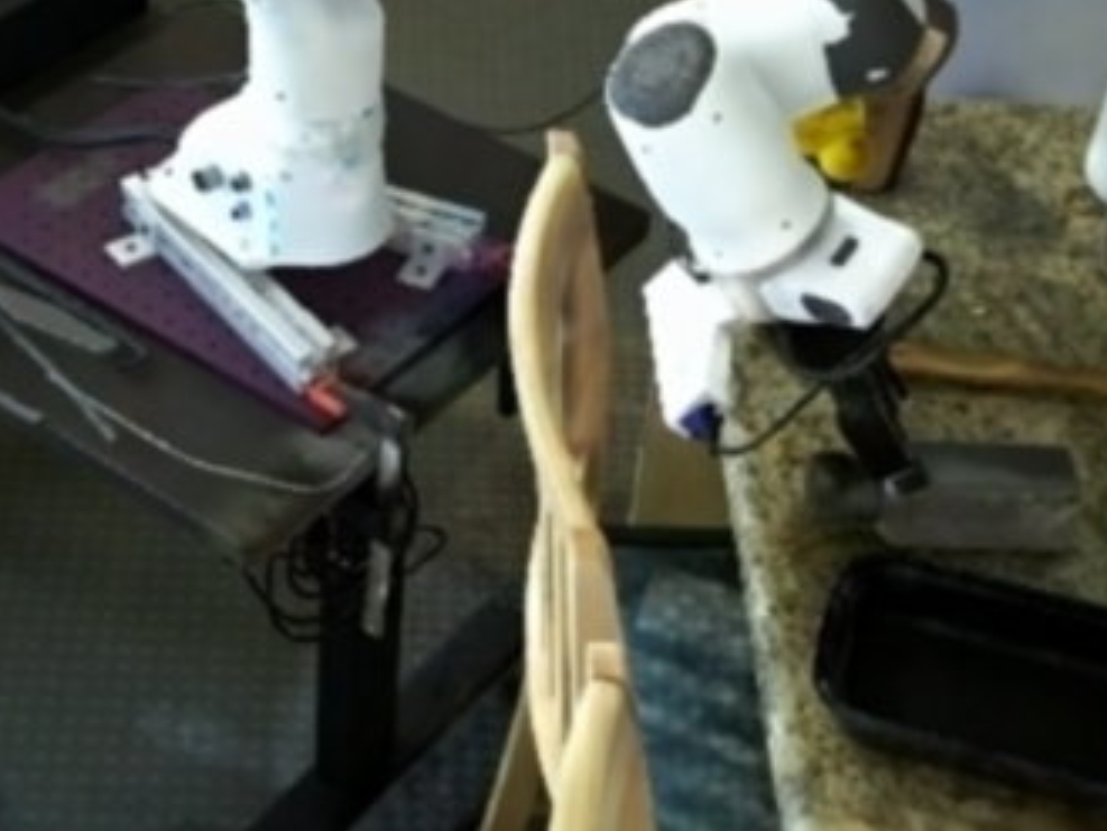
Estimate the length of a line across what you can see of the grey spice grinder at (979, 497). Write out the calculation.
Real span ≈ 7.1 cm
Edges: (977, 548), (982, 441)
Span in pixels = √((982 - 977)² + (548 - 441)²) = 107 px
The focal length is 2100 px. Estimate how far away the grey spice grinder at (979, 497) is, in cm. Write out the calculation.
Distance from the camera = focal length × real span / span in pixels = 2100 × 7.1 / 107 = 139.3 cm
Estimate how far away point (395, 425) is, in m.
1.731
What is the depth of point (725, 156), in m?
1.172
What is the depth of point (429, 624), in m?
2.621
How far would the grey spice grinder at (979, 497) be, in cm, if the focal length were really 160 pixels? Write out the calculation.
Distance from the camera = focal length × real span / span in pixels = 160 × 7.1 / 107 = 10.6 cm
